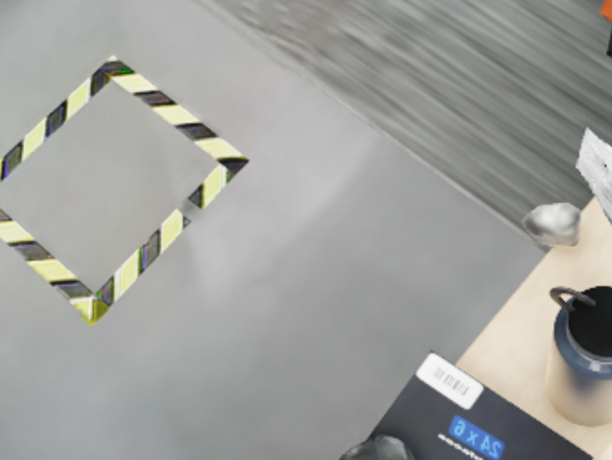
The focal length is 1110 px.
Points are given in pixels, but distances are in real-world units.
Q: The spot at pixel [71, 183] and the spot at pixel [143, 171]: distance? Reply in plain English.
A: That's roughly 17 cm.
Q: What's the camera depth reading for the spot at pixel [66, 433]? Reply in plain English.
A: 229 cm.
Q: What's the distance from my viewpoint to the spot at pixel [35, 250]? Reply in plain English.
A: It's roughly 248 cm from the lens.
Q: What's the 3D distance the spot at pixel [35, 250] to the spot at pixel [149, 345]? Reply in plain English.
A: roughly 36 cm
